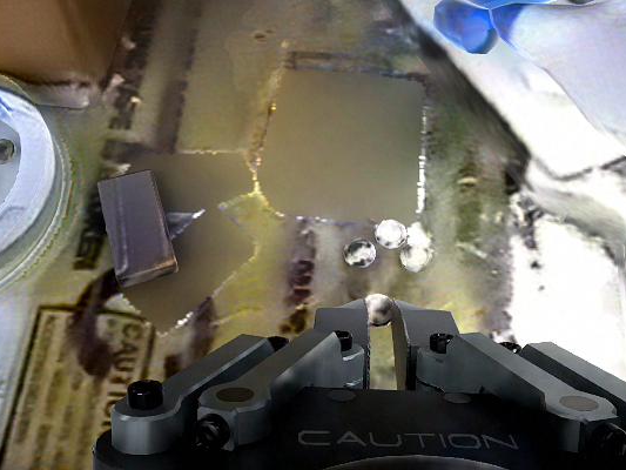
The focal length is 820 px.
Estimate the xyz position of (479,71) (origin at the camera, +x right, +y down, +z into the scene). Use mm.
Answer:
(56, -55, 274)

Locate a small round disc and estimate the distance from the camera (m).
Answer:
(0,154), 0.287 m

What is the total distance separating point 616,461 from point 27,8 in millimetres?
220

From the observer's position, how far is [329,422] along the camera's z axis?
0.425 feet

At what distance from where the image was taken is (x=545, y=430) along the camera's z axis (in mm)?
122

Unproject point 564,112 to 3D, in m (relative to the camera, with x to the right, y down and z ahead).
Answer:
(0.082, -0.040, 0.264)

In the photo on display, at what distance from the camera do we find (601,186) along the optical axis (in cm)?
25.1

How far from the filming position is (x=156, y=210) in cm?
26.9

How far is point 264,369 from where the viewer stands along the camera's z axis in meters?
0.135

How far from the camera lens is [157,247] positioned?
0.262 m

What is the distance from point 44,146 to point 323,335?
6.09 inches

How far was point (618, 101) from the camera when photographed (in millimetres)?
120

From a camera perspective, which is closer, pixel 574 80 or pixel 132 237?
pixel 574 80

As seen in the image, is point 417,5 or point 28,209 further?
point 417,5

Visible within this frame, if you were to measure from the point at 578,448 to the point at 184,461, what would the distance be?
0.186 ft

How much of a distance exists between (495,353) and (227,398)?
0.050 meters

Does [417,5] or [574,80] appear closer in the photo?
[574,80]

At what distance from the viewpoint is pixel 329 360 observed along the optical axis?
15.3cm
